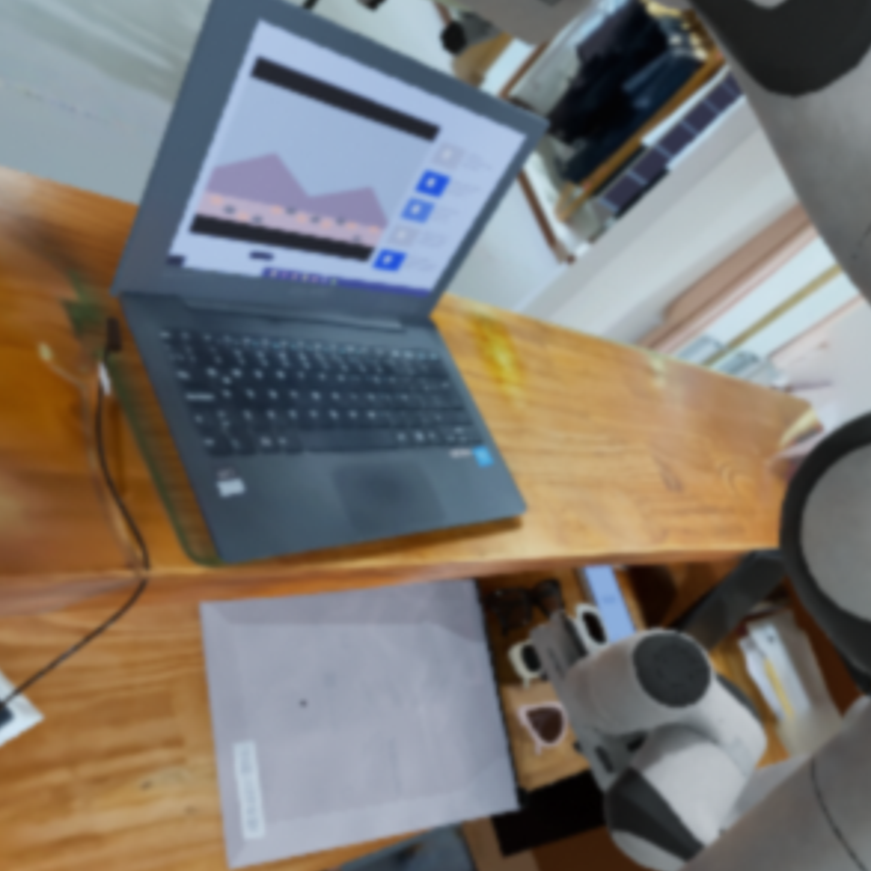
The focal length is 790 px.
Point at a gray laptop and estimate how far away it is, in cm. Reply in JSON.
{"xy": [364, 423], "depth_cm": 69.0}
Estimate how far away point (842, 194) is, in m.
0.347
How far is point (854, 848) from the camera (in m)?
0.336
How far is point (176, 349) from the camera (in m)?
0.587
